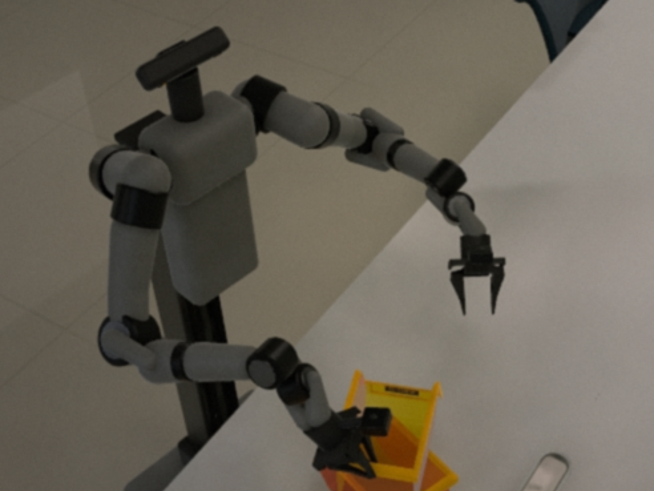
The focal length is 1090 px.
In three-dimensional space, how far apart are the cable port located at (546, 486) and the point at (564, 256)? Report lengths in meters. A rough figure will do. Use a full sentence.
The straight-line distance between the cable port located at (546, 486) and the point at (564, 256) is 0.6 m.
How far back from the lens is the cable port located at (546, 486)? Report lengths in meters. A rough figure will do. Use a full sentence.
From where the picture was taken, the cable port located at (546, 486) is about 2.0 m away.
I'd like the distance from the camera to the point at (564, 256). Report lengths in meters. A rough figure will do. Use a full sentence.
Relative to the camera, the point at (564, 256) sits at a depth of 2.4 m.
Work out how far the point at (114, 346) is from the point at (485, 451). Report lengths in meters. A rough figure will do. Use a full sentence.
From the point at (114, 346) to the point at (485, 451) it is 0.7 m.
